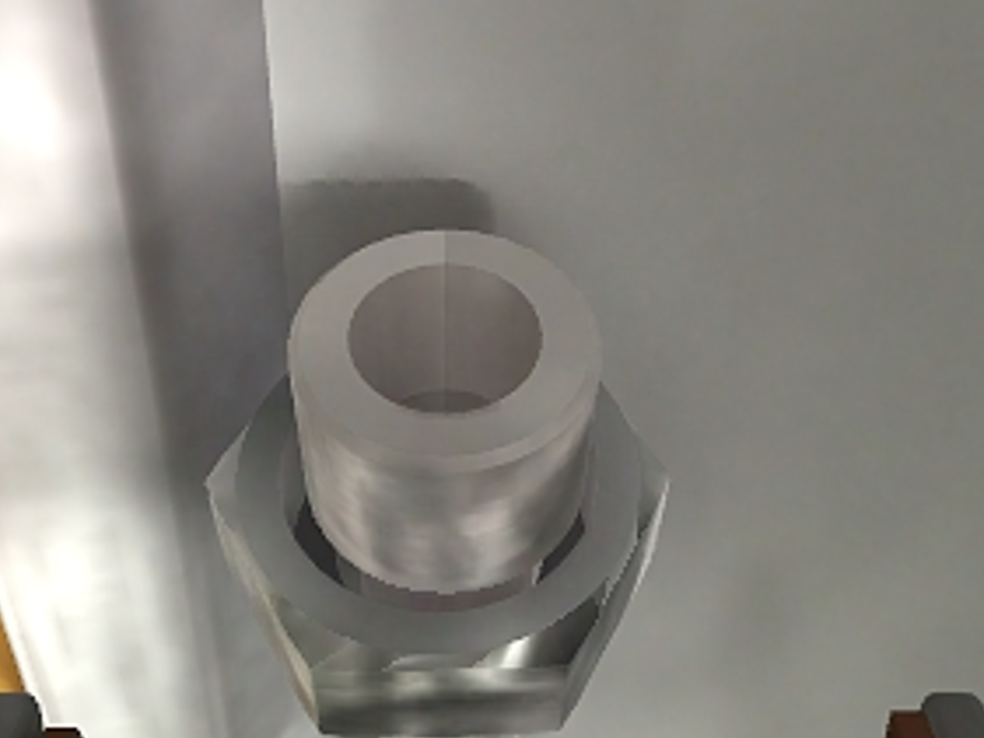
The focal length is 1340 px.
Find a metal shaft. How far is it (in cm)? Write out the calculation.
Position in the image: (400, 344)
Endpoints: (283, 671), (661, 510)
Size in pixels = √((661 - 283)² + (671 - 510)²) = 411 px
Actual size ≈ 4.2 cm
Depth = focal length × actual size / size in pixels = 1340 × 4.2 / 411 = 13.7 cm
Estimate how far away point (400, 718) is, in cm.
13.8
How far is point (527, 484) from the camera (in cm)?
11.9
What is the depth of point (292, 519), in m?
0.15
